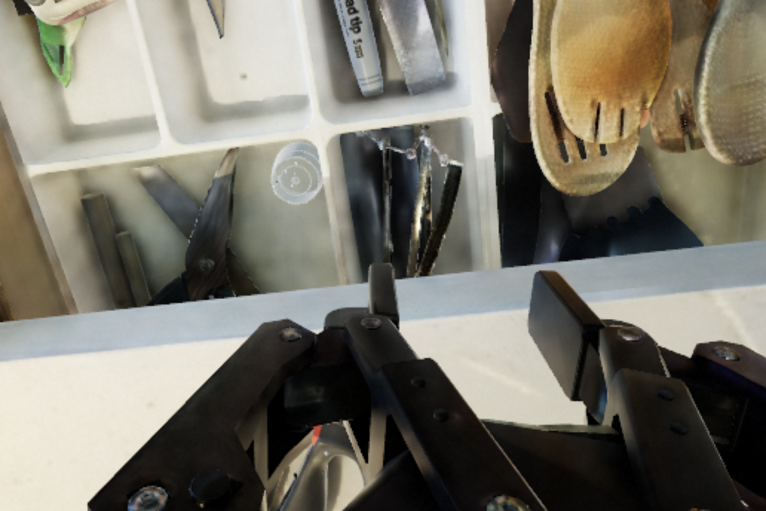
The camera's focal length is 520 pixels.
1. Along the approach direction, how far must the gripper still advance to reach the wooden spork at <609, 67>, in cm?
11.5 cm
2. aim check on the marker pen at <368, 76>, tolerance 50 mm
no
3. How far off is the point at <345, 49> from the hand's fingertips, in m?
0.206 m
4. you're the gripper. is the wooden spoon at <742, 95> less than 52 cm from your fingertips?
yes
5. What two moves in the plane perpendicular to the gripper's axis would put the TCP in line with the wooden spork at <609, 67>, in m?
0.092 m to the right / 0.069 m up
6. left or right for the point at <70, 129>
left
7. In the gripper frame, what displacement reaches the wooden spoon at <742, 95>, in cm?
16.9 cm to the right / 5.4 cm up / 12.6 cm forward
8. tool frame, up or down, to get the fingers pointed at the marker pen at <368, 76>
up
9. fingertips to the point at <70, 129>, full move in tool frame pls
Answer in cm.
23.1 cm to the left / 2.6 cm up / 19.2 cm forward
